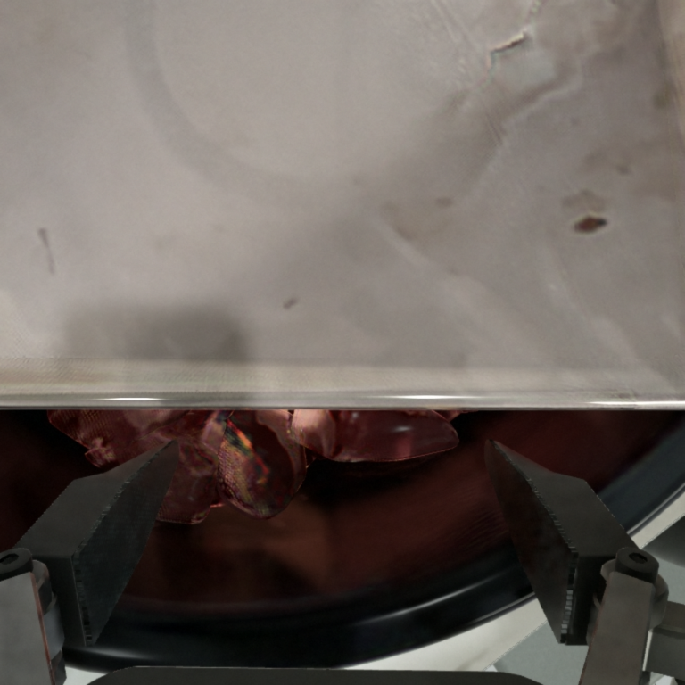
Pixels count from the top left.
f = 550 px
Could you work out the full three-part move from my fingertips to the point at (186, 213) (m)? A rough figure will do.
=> 0.04 to the left / 0.06 up / 0.01 forward
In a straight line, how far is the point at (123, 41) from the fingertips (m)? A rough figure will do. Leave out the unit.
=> 0.13
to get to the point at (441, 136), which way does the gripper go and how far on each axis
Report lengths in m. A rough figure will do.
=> 0.03 to the right / 0.09 up / 0.02 forward
